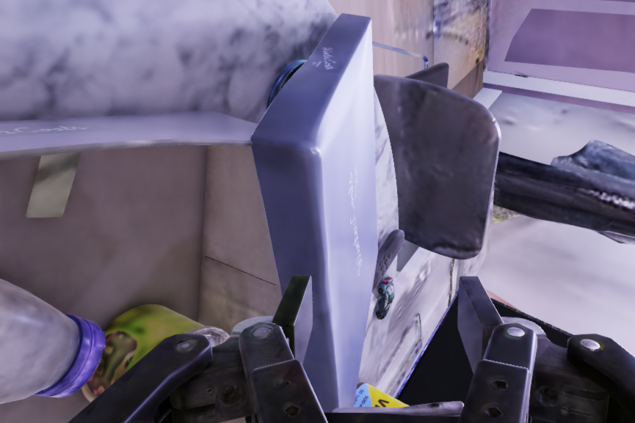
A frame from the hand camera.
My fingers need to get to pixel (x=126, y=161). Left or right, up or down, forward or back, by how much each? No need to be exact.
Left by 17cm, up by 3cm, forward by 13cm.
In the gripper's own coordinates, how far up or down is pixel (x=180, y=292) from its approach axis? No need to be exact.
Down by 9cm.
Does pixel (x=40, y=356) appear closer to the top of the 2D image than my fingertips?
No.
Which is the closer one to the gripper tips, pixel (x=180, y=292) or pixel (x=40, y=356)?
Pixel (x=40, y=356).
